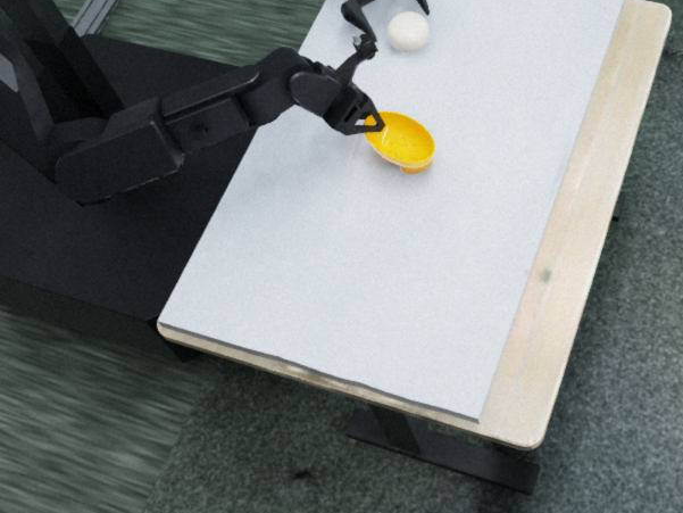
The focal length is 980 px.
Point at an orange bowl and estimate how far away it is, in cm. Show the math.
Location: (402, 134)
Opposite edges: (389, 162), (416, 120)
Span in pixels = sqrt((416 - 389)^2 + (162 - 120)^2) = 50 px
True span: about 8.0 cm
Depth = focal length * true span / span in pixels = 980 * 8.0 / 50 = 156.8 cm
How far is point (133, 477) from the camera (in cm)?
195.6
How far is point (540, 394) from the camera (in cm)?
135.7
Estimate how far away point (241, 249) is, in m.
1.50
